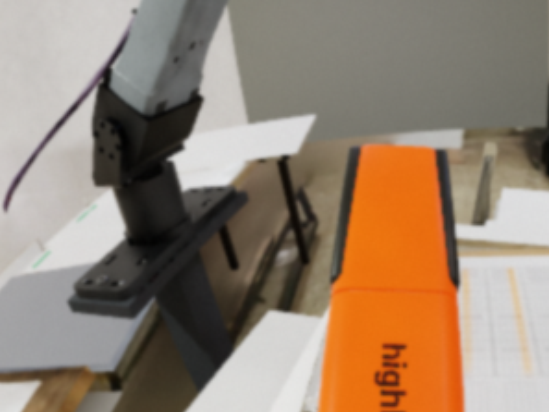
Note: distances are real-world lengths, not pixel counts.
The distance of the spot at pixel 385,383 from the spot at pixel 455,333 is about 16 mm.
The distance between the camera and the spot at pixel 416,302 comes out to 77 mm.
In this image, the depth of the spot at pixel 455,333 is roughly 72 mm.
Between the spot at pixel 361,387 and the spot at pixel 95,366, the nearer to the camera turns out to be the spot at pixel 361,387.
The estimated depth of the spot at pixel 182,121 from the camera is 384 mm.
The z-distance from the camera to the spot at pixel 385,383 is 68 mm.
